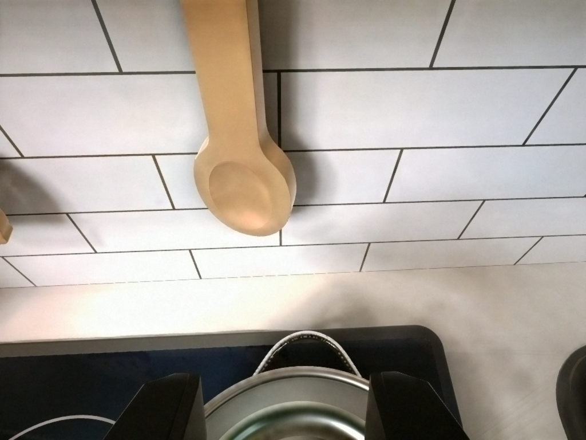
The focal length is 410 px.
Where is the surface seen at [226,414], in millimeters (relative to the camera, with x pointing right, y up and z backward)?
(-28, -83, -176)

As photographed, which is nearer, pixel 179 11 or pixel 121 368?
pixel 179 11

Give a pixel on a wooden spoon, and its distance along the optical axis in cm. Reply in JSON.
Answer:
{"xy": [239, 177], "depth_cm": 14.3}

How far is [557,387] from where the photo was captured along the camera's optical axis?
22.0cm

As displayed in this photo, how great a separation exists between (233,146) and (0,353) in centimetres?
19.4

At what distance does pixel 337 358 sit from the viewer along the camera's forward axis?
224mm

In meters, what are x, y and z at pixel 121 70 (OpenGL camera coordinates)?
(-0.053, 0.047, -0.128)

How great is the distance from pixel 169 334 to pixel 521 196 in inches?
7.79

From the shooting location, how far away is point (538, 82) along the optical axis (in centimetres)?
14.0

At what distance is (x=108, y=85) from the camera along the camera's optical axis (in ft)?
0.436

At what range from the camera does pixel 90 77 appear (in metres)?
0.130

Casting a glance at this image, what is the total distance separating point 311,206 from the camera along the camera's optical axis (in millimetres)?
195

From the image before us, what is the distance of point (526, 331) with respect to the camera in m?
0.237

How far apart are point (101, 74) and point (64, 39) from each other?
1.4 cm

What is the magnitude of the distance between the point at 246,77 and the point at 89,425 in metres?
0.192

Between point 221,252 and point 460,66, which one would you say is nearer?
point 460,66

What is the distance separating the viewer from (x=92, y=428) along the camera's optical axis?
0.668 ft

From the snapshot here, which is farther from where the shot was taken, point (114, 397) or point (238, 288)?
point (238, 288)
